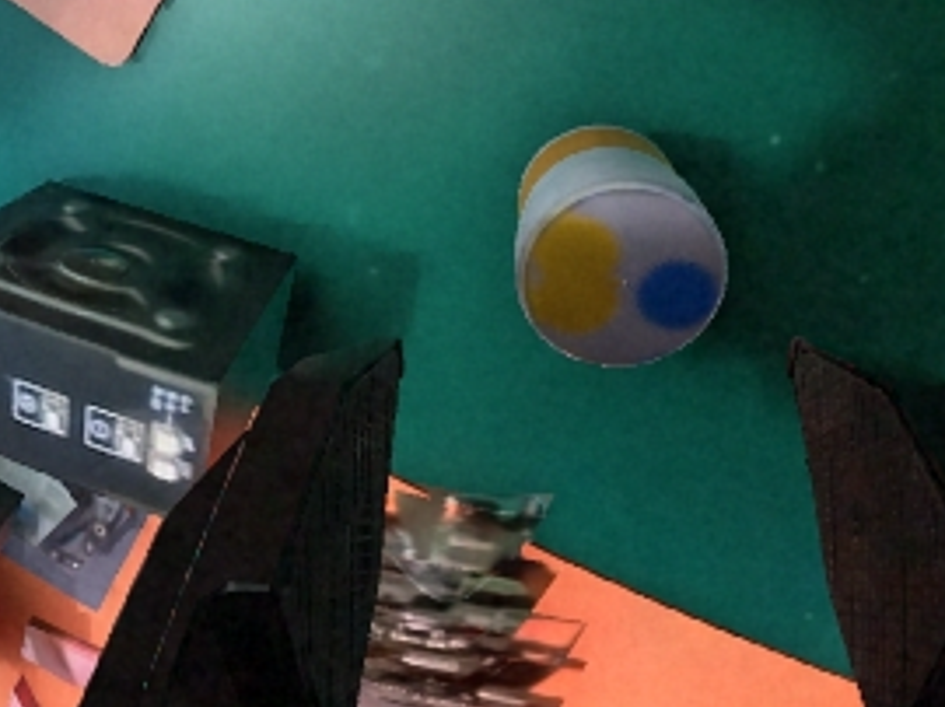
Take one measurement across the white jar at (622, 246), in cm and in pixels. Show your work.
Physical size ≈ 3.2 cm
Edge pixels: (515, 246), (724, 246)
Size in pixels = 724 - 515 = 209 px
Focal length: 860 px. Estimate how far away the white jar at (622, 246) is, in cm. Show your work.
Distance from the camera = focal length × physical size / size in pixels = 860 × 3.2 / 209 = 13.2 cm
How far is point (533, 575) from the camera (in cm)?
19.8
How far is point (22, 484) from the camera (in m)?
0.170
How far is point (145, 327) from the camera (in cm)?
12.6
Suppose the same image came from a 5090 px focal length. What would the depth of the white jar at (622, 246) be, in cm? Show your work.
Distance from the camera = focal length × physical size / size in pixels = 5090 × 3.2 / 209 = 77.9 cm
